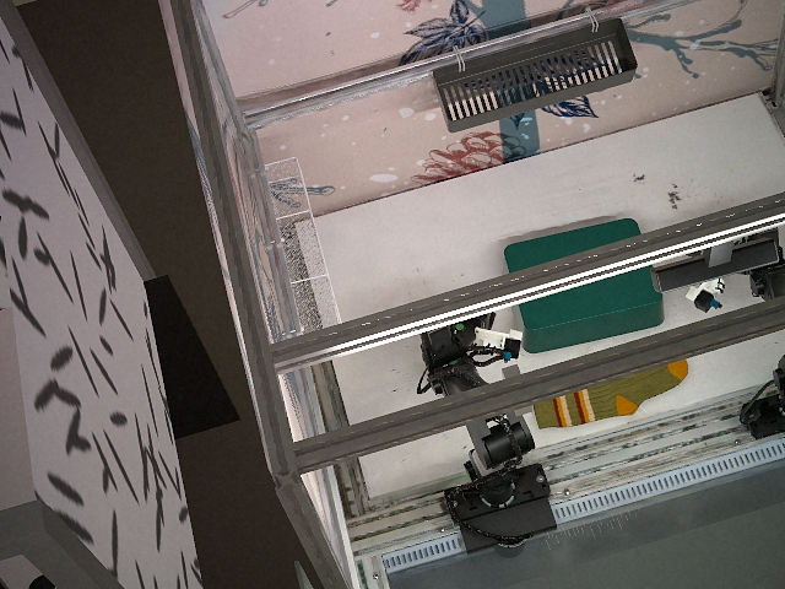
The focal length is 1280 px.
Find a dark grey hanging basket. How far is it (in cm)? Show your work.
Position in the image: (561, 47)
Edge pixels: (436, 94), (628, 39)
Size in pixels = √((628 - 436)² + (94 - 39)²) = 200 px
Physical size ≈ 40.5 cm
Distance from the camera = focal length · physical size / size in pixels = 1280 · 40.5 / 200 = 259.2 cm
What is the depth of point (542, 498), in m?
2.484
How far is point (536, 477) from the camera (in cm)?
249.5
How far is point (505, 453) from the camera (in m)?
2.131
